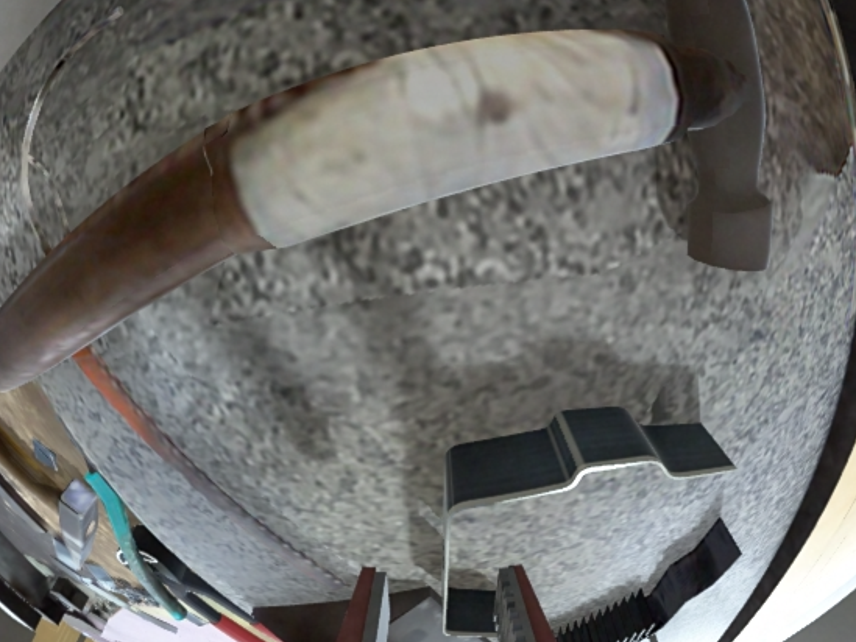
the bent strip at [697, 572] depth estimate: 5.4 inches
remaining end effector advance to the teal handled pliers: 2.1 inches
vertical gripper jog to the surface at [240, 613] in wrist frame: 4.9 inches down
fingertips to the saw blade along approach axis: 0.8 inches
